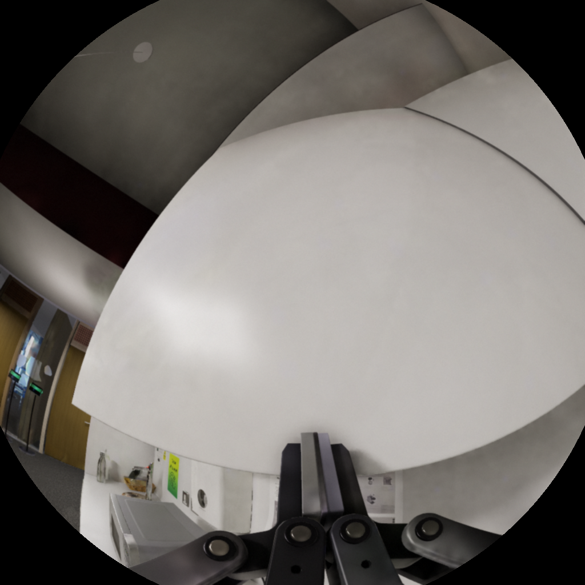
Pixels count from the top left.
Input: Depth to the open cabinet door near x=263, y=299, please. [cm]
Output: 14.0 cm
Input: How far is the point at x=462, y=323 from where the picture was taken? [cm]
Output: 9.2 cm
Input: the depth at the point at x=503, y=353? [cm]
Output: 7.3 cm
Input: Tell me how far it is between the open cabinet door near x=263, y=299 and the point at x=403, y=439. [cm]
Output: 11.1 cm
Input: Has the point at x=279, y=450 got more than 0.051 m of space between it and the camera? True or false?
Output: true
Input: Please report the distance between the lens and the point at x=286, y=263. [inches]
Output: 6.1 in
